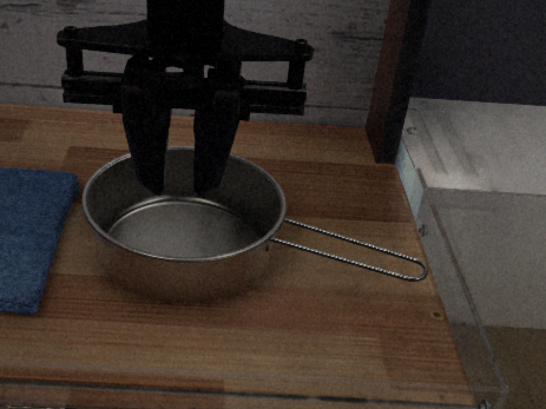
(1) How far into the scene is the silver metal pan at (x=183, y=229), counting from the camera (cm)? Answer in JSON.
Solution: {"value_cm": 39.3}
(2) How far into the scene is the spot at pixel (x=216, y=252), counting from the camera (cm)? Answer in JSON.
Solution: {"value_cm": 37.9}
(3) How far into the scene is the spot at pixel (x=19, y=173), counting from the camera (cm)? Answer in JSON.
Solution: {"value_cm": 41.3}
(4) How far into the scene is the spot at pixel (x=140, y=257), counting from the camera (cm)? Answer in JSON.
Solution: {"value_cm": 32.7}
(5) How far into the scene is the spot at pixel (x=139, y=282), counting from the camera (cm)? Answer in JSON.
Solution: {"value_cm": 33.8}
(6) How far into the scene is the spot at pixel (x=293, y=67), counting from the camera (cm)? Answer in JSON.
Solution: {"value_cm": 30.2}
